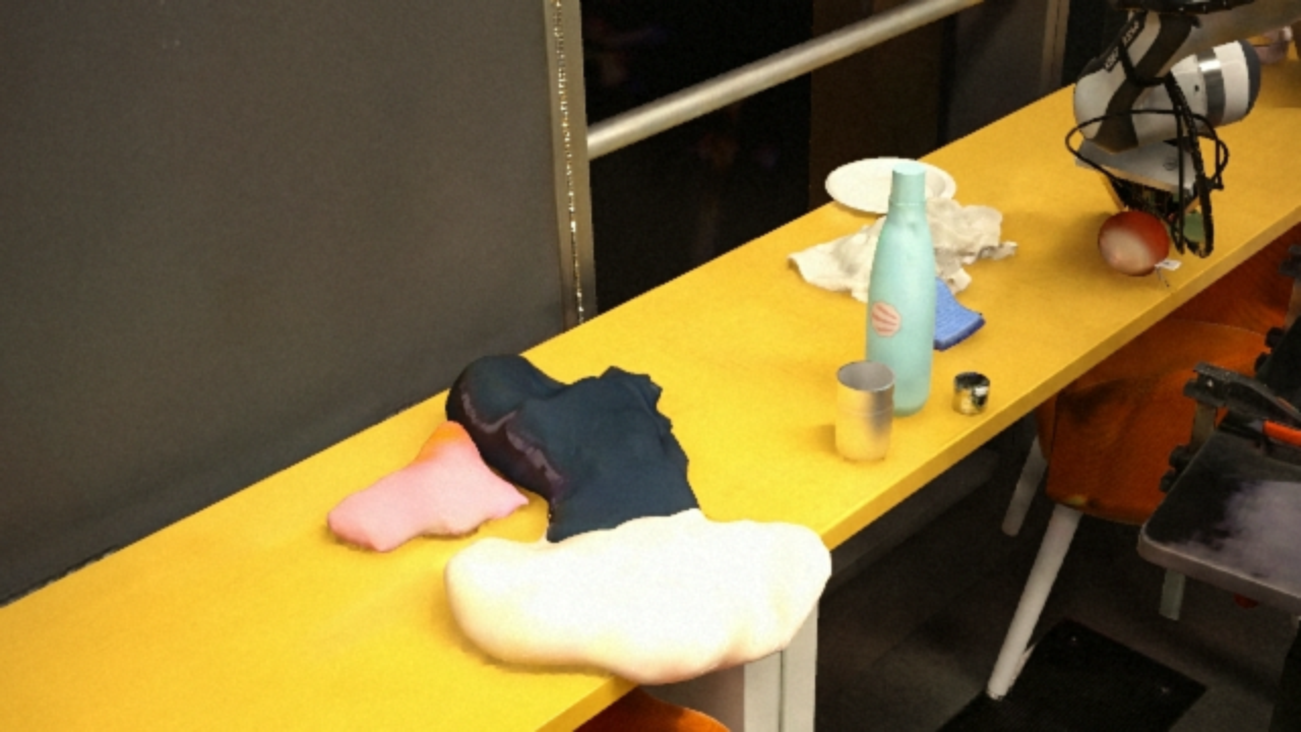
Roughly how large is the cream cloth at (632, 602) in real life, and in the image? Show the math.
True size ~ 33.0 cm
Opposite edges: (459, 627), (831, 575)
Size in the image = sqrt((831 - 459)**2 + (627 - 575)**2) = 376 px
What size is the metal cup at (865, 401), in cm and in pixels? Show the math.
True size ~ 9.9 cm
Opposite edges: (865, 360), (865, 461)
Size in the image = 461 - 360 = 101 px
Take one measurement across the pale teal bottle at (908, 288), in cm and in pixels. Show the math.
True size ~ 6.6 cm
Opposite edges: (868, 286), (936, 290)
Size in the image = sqrt((936 - 868)**2 + (290 - 286)**2) = 68 px
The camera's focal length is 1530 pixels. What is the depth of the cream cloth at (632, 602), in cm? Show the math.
Depth = focal length * true size / size in the image = 1530 * 33.0 / 376 = 134.3 cm
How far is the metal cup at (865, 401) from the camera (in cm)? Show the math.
Depth = focal length * true size / size in the image = 1530 * 9.9 / 101 = 150.0 cm
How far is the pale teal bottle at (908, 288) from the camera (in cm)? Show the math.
Depth = focal length * true size / size in the image = 1530 * 6.6 / 68 = 148.5 cm
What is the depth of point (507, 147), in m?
1.649
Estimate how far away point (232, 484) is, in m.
1.544
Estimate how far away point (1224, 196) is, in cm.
199.5
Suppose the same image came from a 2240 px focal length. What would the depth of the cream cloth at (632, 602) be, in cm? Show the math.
Depth = focal length * true size / size in the image = 2240 * 33.0 / 376 = 196.6 cm
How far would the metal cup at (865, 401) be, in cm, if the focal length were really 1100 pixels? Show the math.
Depth = focal length * true size / size in the image = 1100 * 9.9 / 101 = 107.8 cm
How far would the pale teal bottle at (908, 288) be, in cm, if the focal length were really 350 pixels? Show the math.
Depth = focal length * true size / size in the image = 350 * 6.6 / 68 = 34.0 cm
